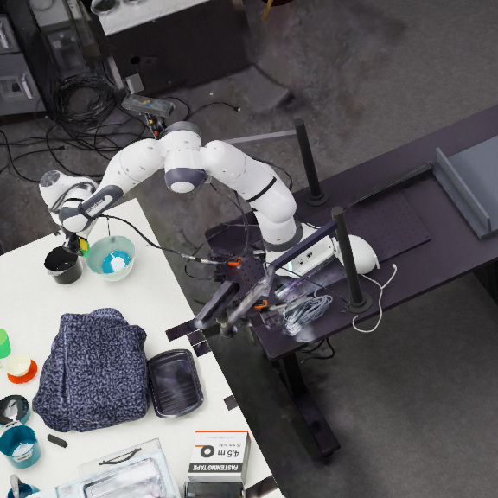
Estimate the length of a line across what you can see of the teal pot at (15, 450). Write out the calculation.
Real span ≈ 14.7 cm
Edges: (8, 423), (30, 466)
Apparent span = √((30 - 8)² + (466 - 423)²) = 48 px
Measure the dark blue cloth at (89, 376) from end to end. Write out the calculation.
Real span ≈ 37.2 cm
Edges: (86, 313), (92, 430)
Apparent span = √((92 - 86)² + (430 - 313)²) = 117 px
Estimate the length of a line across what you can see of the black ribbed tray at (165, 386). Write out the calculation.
Real span ≈ 15.5 cm
Edges: (149, 389), (198, 377)
Apparent span = √((198 - 149)² + (389 - 377)²) = 50 px
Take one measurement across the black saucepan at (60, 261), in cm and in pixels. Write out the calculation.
Real span ≈ 13.1 cm
Edges: (50, 251), (77, 279)
Apparent span = √((77 - 50)² + (279 - 251)²) = 39 px
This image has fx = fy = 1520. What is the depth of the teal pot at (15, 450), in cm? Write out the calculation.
Depth = focal length × real span / apparent span = 1520 × 14.7 / 48 = 465.5 cm
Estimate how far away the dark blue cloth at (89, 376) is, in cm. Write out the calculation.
Depth = focal length × real span / apparent span = 1520 × 37.2 / 117 = 483.3 cm
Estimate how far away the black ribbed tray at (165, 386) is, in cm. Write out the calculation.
Depth = focal length × real span / apparent span = 1520 × 15.5 / 50 = 471.2 cm
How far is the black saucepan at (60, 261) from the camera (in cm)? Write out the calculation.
Depth = focal length × real span / apparent span = 1520 × 13.1 / 39 = 510.6 cm
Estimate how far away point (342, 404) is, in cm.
548.2
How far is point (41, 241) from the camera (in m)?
5.171
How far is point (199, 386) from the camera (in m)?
4.636
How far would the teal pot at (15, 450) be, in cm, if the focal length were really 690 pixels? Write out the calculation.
Depth = focal length × real span / apparent span = 690 × 14.7 / 48 = 211.3 cm
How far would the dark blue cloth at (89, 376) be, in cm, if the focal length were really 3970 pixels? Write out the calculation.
Depth = focal length × real span / apparent span = 3970 × 37.2 / 117 = 1262.3 cm
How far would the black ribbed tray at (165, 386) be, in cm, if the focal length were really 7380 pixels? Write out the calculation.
Depth = focal length × real span / apparent span = 7380 × 15.5 / 50 = 2287.8 cm
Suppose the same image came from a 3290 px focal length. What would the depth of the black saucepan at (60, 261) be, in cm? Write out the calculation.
Depth = focal length × real span / apparent span = 3290 × 13.1 / 39 = 1105.1 cm
